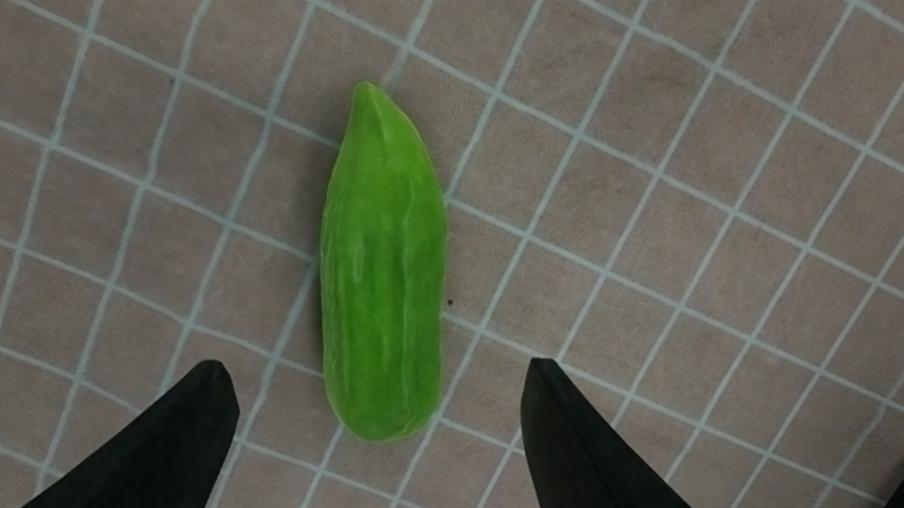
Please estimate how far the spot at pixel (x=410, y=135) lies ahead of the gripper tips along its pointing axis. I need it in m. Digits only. 0.052
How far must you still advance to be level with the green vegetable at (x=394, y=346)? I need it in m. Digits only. 0.018
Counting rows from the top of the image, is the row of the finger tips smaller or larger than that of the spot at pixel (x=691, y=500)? smaller
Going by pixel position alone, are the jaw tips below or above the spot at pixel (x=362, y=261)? below
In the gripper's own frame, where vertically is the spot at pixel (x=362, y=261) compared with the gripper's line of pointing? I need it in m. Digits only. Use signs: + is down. -0.021
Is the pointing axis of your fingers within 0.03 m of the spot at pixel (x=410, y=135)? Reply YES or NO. NO
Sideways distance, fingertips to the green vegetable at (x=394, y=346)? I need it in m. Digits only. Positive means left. -0.002
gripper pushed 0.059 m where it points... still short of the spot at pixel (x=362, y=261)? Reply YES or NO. NO
